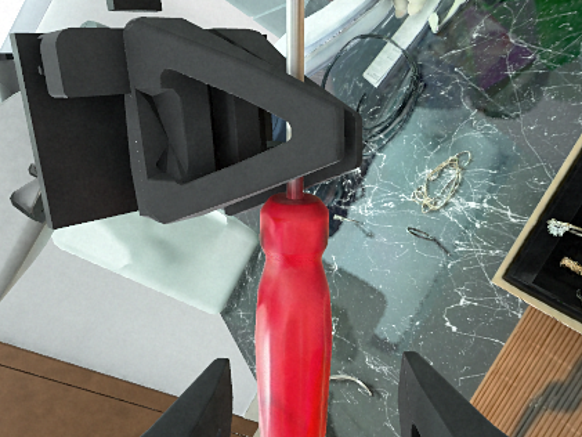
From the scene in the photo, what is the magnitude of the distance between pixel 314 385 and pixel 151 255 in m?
0.47

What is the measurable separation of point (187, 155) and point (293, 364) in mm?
77

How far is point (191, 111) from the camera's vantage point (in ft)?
0.57

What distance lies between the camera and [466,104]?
0.43m

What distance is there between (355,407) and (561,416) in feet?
0.52

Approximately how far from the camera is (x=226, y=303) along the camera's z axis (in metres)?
0.66

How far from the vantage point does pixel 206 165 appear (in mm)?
181

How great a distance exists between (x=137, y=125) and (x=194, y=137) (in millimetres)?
19

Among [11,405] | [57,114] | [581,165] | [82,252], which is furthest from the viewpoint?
[11,405]

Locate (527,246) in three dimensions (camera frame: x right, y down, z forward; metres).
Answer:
(0.120, 0.014, 0.262)

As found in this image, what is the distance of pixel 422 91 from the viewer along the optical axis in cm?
49.5

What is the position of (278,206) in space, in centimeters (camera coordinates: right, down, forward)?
(-0.4, -0.3, 15.5)

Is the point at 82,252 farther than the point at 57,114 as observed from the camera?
Yes

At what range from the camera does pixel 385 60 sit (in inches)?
22.94

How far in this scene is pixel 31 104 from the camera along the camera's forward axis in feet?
0.57

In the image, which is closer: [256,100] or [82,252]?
[256,100]

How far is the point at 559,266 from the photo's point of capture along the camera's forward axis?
0.847ft

